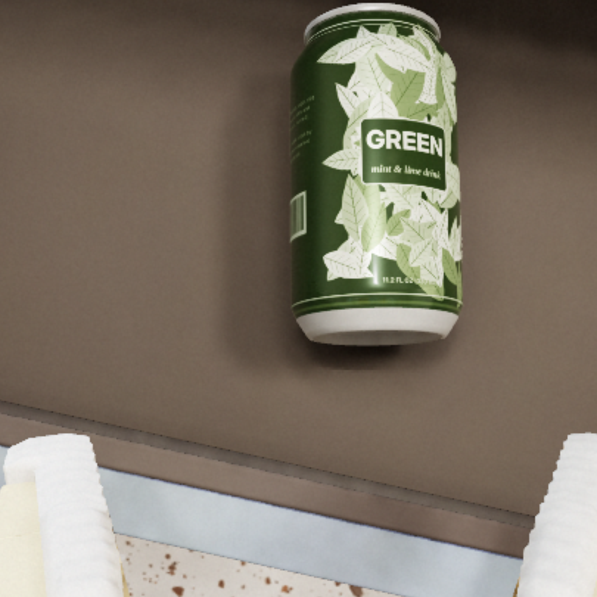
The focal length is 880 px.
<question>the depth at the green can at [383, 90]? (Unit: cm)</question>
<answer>around 31.7 cm</answer>
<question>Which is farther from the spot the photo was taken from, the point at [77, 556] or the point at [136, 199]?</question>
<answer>the point at [136, 199]</answer>
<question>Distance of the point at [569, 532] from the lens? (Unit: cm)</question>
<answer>around 14.5 cm</answer>
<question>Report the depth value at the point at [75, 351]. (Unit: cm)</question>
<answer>around 37.4 cm</answer>
